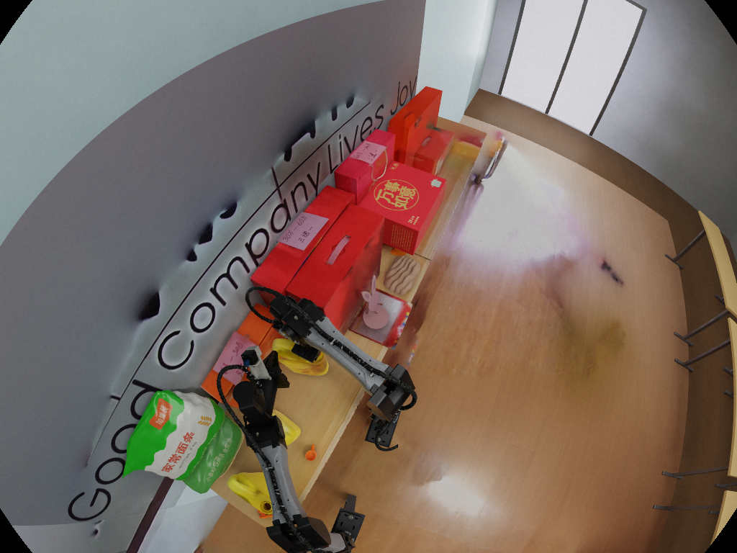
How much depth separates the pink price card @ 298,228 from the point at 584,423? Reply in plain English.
Close to 609 mm.
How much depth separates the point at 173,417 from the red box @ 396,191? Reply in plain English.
Close to 542 mm.
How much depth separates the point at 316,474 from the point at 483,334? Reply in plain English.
Close to 986 mm.
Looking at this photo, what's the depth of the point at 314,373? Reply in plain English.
Close to 956 mm.
